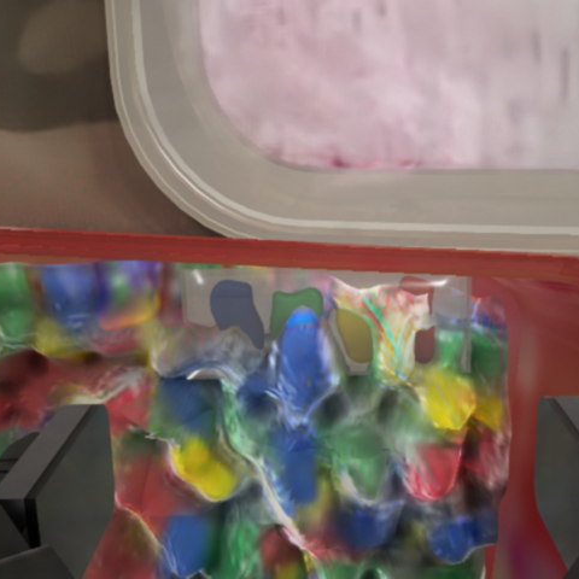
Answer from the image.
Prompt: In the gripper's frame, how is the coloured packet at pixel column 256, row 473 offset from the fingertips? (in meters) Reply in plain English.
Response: In the gripper's frame, the offset from the fingertips to the coloured packet at pixel column 256, row 473 is 0.018 m to the left, 0.041 m down and 0.069 m forward.

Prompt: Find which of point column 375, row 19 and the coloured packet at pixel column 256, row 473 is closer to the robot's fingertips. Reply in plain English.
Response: Among point column 375, row 19 and the coloured packet at pixel column 256, row 473, the end effector's fingertips are closer to the coloured packet at pixel column 256, row 473.

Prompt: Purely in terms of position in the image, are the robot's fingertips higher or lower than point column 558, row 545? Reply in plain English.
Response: In the image, the robot's fingertips appear higher than point column 558, row 545.

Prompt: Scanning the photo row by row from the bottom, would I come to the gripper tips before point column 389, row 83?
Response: Yes.

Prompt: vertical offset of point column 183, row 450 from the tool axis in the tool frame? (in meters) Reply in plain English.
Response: The up/down move of the end effector in its own frame that lines it up with point column 183, row 450 is 0.028 m down.

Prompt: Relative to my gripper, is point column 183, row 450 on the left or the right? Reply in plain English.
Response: To grasp point column 183, row 450, the jaws have to slide left.

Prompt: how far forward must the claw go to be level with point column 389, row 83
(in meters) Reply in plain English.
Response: Ignoring sideways offset, point column 389, row 83 is ahead of the fingertips along the gripper's axis by 0.072 m.

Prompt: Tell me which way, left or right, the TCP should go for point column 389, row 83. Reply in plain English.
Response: Relative to my fingers, point column 389, row 83 is on my right.

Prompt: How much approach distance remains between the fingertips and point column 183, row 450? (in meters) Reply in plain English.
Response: The approach-axis offset between the TCP and point column 183, row 450 is 0.057 m.

